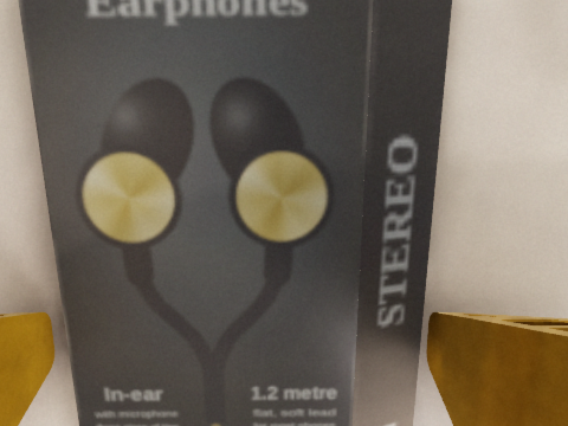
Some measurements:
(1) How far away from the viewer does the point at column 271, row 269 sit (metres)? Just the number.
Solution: 0.080
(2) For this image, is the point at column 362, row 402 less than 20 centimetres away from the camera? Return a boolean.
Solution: true
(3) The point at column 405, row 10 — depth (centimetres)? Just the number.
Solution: 7.2
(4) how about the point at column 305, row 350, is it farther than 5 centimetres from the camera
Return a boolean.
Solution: true
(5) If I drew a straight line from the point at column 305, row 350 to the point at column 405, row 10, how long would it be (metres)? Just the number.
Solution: 0.079
